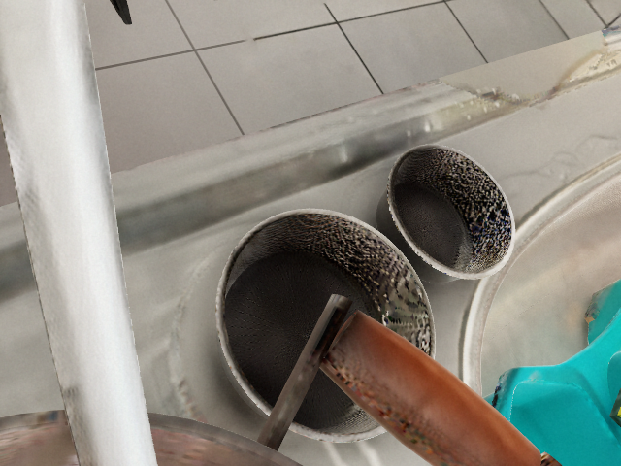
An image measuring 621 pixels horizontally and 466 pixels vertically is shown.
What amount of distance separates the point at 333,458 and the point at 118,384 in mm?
119

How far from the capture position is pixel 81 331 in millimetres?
123

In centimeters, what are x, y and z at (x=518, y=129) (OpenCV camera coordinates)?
(11.8, -5.9, 34.0)

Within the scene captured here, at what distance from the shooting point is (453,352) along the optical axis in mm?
260

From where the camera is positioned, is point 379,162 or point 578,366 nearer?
point 379,162

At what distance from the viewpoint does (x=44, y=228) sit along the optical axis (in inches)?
4.87

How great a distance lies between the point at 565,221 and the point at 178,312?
1.015 feet

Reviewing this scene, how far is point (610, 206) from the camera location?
18.51 inches

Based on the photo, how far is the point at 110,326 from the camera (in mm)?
126

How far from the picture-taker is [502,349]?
41.4 cm

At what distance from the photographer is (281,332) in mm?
233

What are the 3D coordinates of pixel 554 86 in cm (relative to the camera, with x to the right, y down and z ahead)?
(15.0, -9.0, 36.7)

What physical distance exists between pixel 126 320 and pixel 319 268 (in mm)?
130

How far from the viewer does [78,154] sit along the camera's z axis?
12.9 cm

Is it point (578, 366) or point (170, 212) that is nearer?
point (170, 212)

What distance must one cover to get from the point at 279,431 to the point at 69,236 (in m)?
0.064

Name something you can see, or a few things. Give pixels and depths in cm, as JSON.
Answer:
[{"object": "small dark round cup", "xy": [456, 191], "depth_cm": 29.1}]
